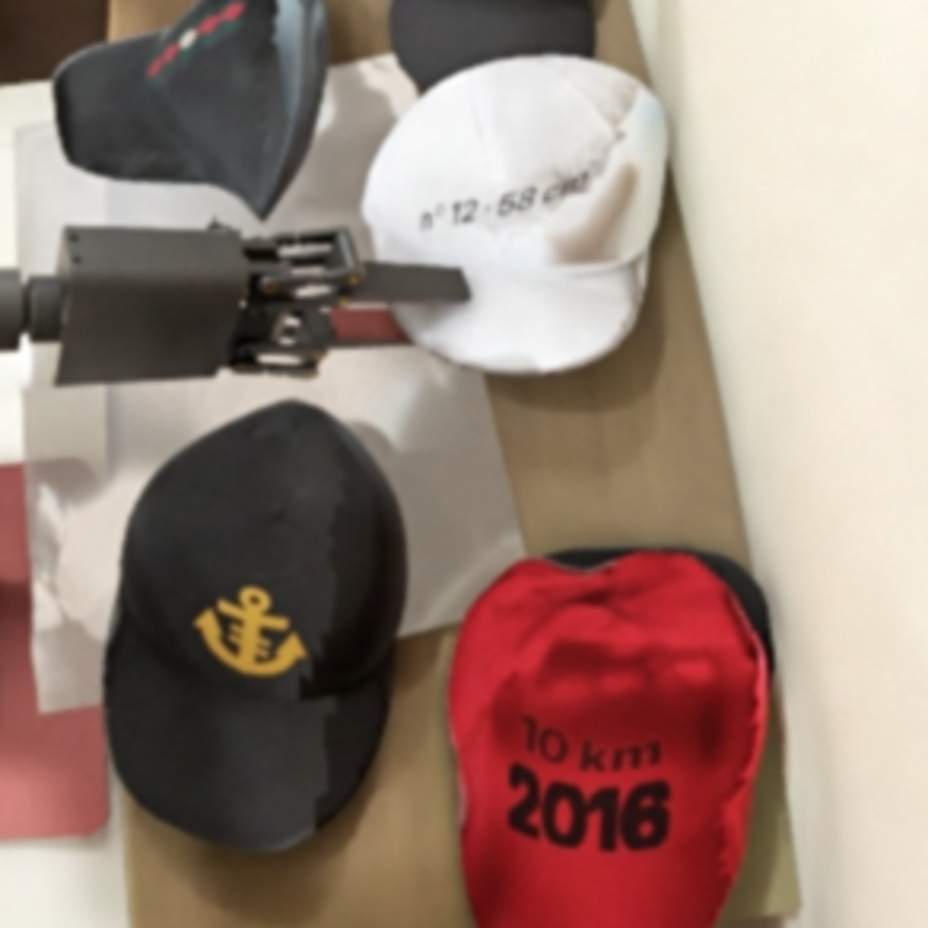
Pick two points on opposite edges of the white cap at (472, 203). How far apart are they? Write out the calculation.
Actual size ≈ 17.6 cm
Edges: (369, 183), (648, 238)
Apparent size = √((648 - 369)² + (238 - 183)²) = 284 px
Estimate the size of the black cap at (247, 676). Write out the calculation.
Actual size ≈ 23.8 cm
Edges: (224, 844), (287, 397)
Apparent size = √((287 - 224)² + (844 - 397)²) = 451 px
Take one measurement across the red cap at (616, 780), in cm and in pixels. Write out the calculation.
Actual size ≈ 16.2 cm
Edges: (457, 780), (755, 780)
Apparent size = 755 - 457 = 298 px
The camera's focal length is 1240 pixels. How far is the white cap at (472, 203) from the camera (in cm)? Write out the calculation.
Distance from the camera = focal length · actual size / apparent size = 1240 · 17.6 / 284 = 76.8 cm
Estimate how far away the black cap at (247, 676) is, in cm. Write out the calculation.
Distance from the camera = focal length · actual size / apparent size = 1240 · 23.8 / 451 = 65.4 cm
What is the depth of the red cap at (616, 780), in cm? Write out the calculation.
Distance from the camera = focal length · actual size / apparent size = 1240 · 16.2 / 298 = 67.4 cm
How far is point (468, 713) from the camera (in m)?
0.66
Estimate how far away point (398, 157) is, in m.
0.75
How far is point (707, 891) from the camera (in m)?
0.60
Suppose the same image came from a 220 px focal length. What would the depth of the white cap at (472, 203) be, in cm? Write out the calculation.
Distance from the camera = focal length · actual size / apparent size = 220 · 17.6 / 284 = 13.6 cm
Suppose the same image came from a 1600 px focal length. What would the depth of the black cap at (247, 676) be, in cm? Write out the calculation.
Distance from the camera = focal length · actual size / apparent size = 1600 · 23.8 / 451 = 84.4 cm
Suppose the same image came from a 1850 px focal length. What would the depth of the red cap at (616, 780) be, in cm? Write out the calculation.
Distance from the camera = focal length · actual size / apparent size = 1850 · 16.2 / 298 = 100.6 cm
